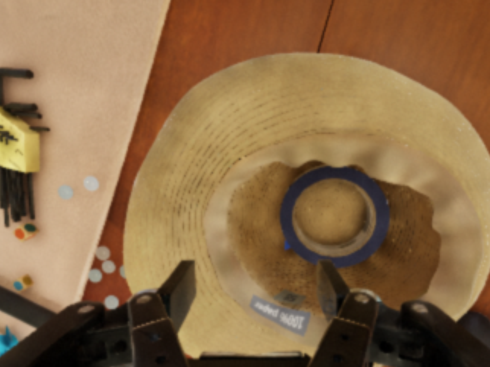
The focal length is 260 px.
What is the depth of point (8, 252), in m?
0.37
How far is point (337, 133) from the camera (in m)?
0.19
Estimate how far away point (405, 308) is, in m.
0.09
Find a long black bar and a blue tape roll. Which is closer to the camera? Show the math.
Long black bar: pixel (6, 297), depth ≈ 34.7 cm
Blue tape roll: pixel (361, 244), depth ≈ 26.7 cm
Comparison: 26.7 < 34.7
Answer: blue tape roll
